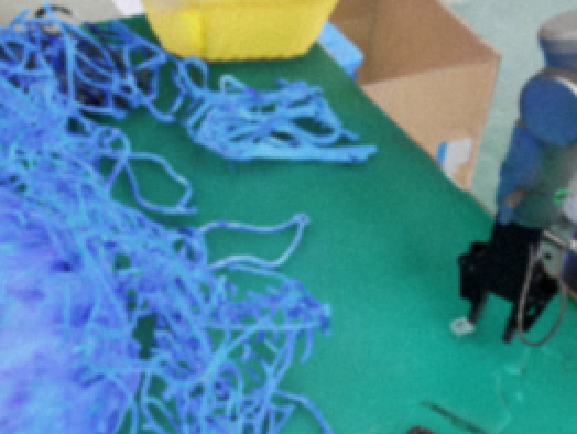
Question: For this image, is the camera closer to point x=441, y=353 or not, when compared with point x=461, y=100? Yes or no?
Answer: Yes

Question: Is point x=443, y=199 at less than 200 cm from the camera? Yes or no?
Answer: Yes

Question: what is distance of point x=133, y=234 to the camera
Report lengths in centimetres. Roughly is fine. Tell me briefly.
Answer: Somewhere near 88 cm.

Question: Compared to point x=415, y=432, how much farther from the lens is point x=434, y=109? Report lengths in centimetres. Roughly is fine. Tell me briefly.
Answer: About 109 cm further away.

